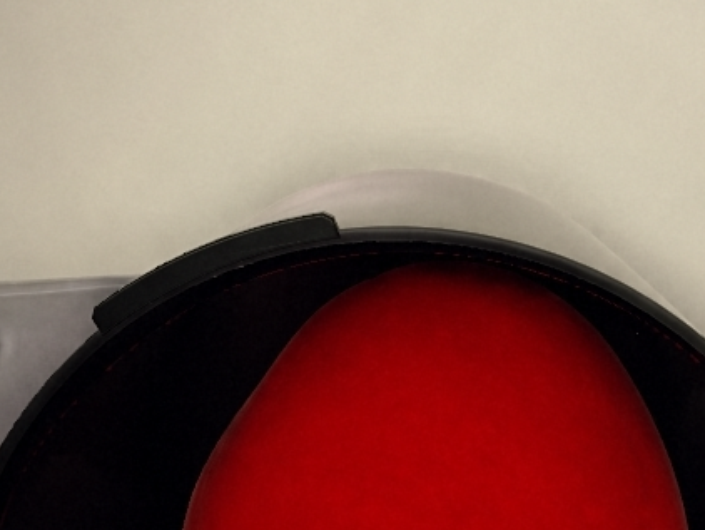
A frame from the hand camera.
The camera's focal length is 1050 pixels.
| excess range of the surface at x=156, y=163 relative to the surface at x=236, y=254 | 9.6 cm. |
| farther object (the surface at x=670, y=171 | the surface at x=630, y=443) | The surface at x=670, y=171. |
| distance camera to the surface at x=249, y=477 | 15.1 cm. |
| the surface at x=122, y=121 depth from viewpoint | 21.9 cm. |
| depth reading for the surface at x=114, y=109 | 21.8 cm. |
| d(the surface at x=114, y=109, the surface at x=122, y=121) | 0.3 cm. |
